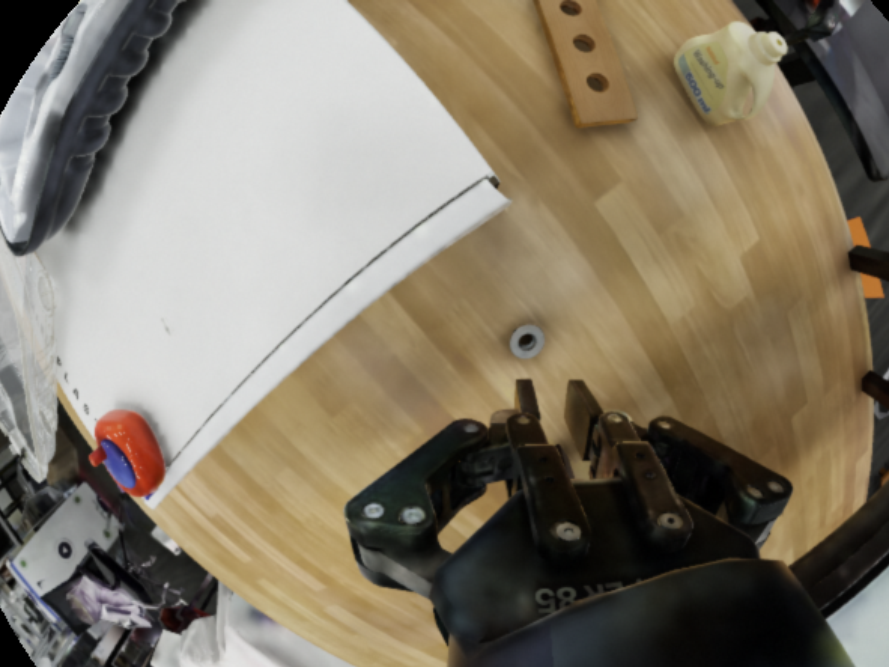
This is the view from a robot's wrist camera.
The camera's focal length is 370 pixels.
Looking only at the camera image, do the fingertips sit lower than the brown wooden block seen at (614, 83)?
yes
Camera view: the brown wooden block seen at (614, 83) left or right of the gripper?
right
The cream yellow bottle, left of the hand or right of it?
right
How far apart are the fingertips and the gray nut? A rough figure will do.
3in
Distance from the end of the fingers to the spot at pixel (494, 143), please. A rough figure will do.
6in
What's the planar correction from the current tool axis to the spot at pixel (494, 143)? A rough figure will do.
left by 1in; up by 5in
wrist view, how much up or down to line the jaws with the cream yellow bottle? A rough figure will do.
up by 7in
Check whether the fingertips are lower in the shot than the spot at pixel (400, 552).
no
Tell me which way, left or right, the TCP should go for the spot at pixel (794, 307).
right
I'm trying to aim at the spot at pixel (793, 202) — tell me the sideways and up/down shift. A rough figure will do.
right by 9in; up by 5in
